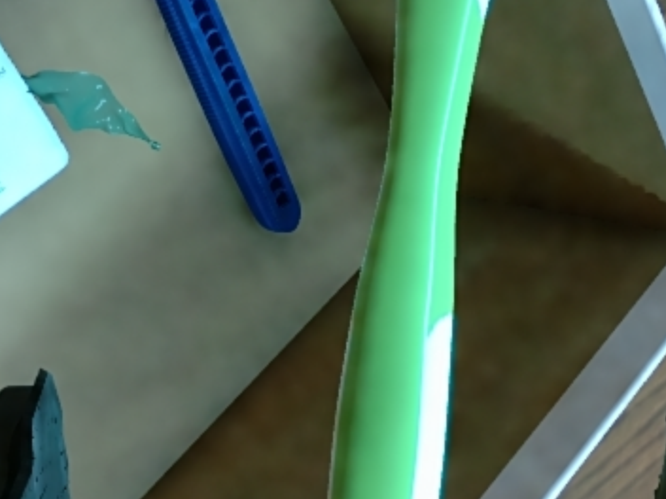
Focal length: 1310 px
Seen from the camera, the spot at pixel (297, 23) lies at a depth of 33.0 centimetres.
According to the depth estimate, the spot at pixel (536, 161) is 32.4 centimetres from the camera.
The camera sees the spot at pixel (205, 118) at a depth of 31.8 centimetres.
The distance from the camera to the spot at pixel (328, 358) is 33.1 centimetres.
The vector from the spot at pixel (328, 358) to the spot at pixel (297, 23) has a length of 8.5 centimetres.
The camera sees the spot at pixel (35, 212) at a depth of 29.4 centimetres.
